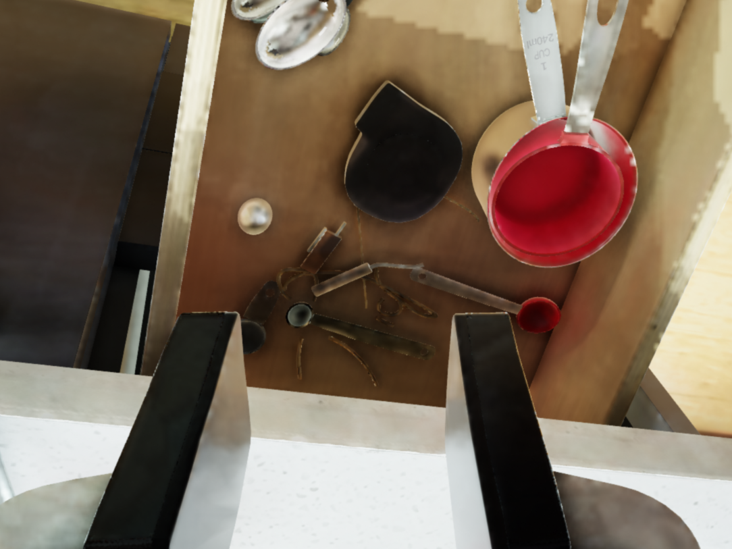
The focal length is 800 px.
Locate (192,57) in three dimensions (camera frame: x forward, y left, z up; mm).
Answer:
(324, 70, 88)

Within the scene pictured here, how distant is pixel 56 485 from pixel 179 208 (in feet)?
0.945

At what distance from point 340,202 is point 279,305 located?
0.077 m

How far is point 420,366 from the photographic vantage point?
53.0 centimetres

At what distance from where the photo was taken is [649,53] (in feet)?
1.465

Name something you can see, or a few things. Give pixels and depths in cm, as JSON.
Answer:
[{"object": "dark measuring spoon", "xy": [251, 325], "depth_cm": 49.2}, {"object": "large measuring cup", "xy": [543, 34], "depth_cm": 39.0}, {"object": "red measuring cup", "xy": [554, 218], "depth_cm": 47.7}, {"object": "round measuring spoon", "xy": [301, 309], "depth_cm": 49.3}]

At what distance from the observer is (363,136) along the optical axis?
0.432 meters

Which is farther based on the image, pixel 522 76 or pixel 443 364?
pixel 443 364

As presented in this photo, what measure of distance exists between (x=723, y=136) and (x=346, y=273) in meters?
0.217

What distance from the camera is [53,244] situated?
1.522 feet

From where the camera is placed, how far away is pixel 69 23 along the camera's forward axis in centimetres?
88.6

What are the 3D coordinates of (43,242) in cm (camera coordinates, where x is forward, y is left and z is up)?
(46.4, 18.6, 1.9)

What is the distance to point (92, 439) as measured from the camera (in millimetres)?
327

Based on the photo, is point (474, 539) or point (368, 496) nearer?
point (474, 539)

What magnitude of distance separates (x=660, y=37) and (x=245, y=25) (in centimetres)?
22.8

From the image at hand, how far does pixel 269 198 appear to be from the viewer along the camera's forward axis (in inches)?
17.92

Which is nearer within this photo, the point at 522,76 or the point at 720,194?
the point at 720,194

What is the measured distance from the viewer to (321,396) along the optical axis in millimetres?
376
